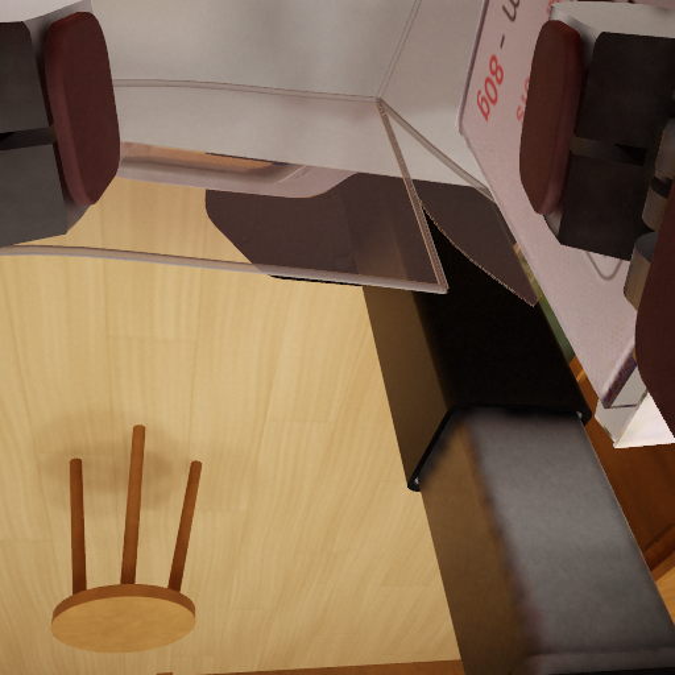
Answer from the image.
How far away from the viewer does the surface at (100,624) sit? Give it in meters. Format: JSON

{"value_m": 1.568}

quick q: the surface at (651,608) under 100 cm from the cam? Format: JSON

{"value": true}

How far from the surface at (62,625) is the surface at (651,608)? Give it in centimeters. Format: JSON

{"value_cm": 141.6}

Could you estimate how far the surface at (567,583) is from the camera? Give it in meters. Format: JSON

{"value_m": 0.497}

